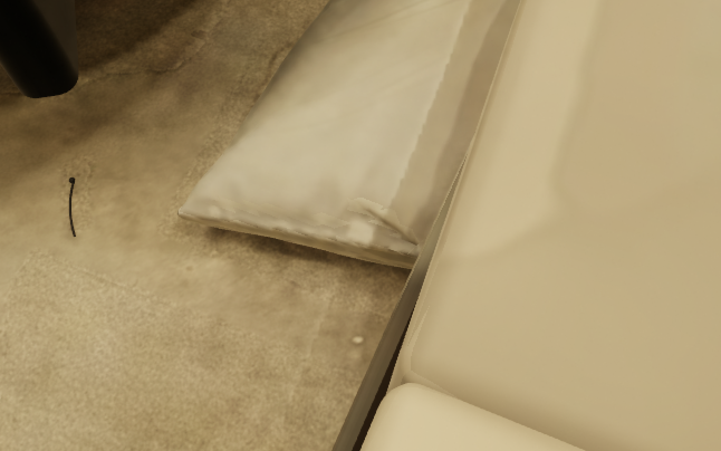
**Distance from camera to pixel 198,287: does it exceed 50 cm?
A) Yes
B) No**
A) Yes

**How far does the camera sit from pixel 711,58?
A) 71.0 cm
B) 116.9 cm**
A) 71.0 cm

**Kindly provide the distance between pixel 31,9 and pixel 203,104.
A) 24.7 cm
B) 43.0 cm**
A) 24.7 cm

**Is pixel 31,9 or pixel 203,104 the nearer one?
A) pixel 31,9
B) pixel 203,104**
A) pixel 31,9

